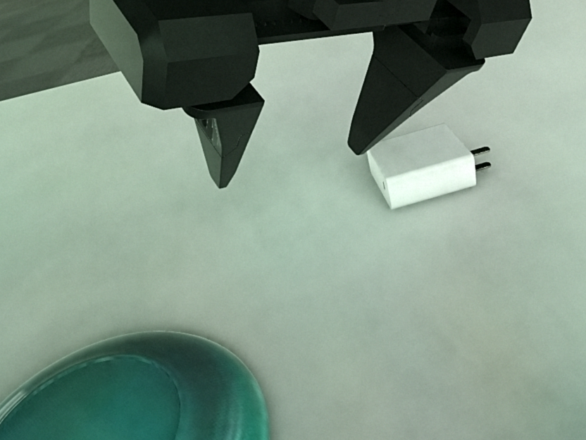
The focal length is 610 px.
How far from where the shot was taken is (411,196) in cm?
42.7

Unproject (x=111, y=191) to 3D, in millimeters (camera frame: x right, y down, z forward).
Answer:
(-165, -26, 559)

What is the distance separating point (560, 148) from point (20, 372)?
0.40 meters

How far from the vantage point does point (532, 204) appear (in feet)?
1.32

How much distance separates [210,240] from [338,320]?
0.14 meters

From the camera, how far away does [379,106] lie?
0.31m

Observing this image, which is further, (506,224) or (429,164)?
(429,164)

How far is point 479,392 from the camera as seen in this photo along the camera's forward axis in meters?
0.29

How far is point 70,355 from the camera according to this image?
0.36 meters

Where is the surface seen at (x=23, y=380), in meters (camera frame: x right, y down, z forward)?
(-0.167, 0.099, 0.378)

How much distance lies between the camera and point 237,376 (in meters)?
0.32

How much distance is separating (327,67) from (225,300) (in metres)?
0.37

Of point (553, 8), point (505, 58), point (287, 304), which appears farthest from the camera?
point (553, 8)

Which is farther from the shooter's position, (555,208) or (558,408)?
(555,208)

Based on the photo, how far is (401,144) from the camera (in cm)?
45.2

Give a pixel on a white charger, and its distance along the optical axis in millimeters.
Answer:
(420, 151), 438 millimeters

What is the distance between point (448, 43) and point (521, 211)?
155 millimetres

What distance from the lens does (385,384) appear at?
31.1 cm
